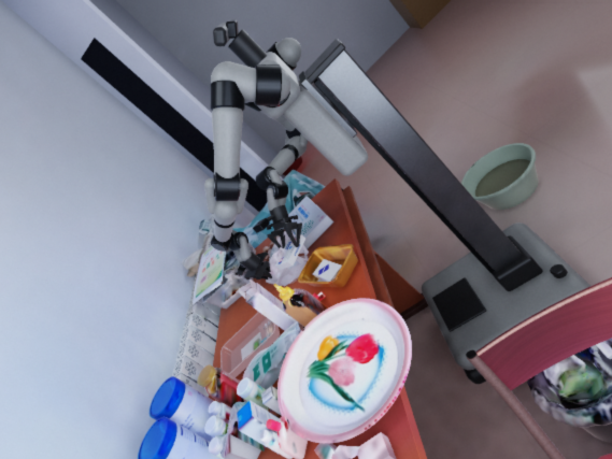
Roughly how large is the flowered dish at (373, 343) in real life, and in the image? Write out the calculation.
Actual size: about 34.1 cm
Edge pixels: (296, 434), (392, 307)
Size in pixels = sqrt((392 - 296)^2 + (434 - 307)^2) = 159 px
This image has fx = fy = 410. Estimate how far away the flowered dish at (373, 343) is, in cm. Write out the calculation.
Depth = focal length * actual size / size in pixels = 410 * 34.1 / 159 = 87.9 cm
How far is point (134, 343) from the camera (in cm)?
150.8
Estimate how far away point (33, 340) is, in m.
1.230
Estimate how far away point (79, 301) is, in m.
1.448
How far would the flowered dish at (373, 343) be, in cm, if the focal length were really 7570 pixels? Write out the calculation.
Depth = focal length * actual size / size in pixels = 7570 * 34.1 / 159 = 1623.5 cm
